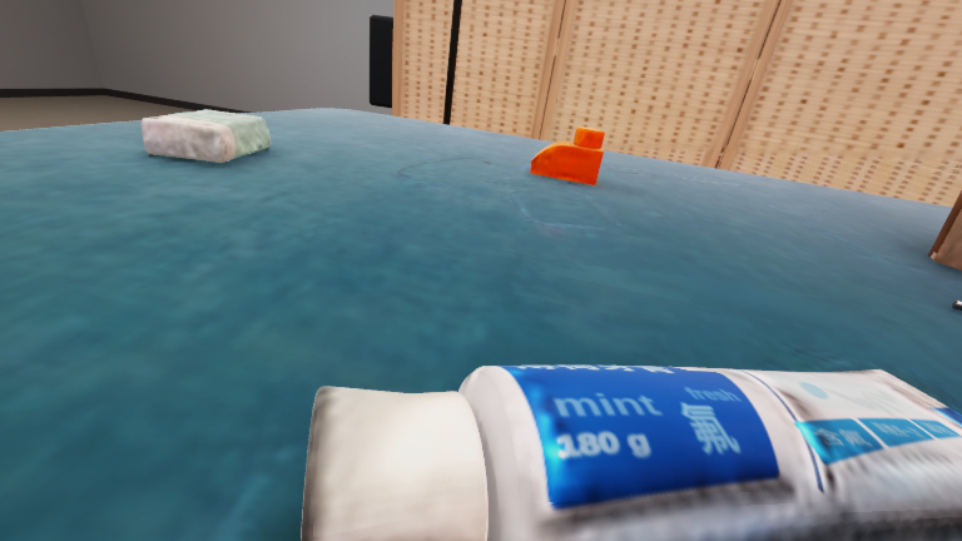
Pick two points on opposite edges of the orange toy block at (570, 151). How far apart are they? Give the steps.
Real span: about 5.3 cm
Edge pixels: (546, 147), (602, 158)
Span in the image = sqrt((602 - 546)^2 + (158 - 147)^2) = 57 px
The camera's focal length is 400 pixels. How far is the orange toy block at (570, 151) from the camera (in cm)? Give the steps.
Depth = focal length * real span / span in the image = 400 * 5.3 / 57 = 37.2 cm
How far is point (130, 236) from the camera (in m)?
0.174
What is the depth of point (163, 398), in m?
0.099
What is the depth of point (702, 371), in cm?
9.2
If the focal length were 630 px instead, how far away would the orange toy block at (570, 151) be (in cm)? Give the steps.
Depth = focal length * real span / span in the image = 630 * 5.3 / 57 = 58.6 cm
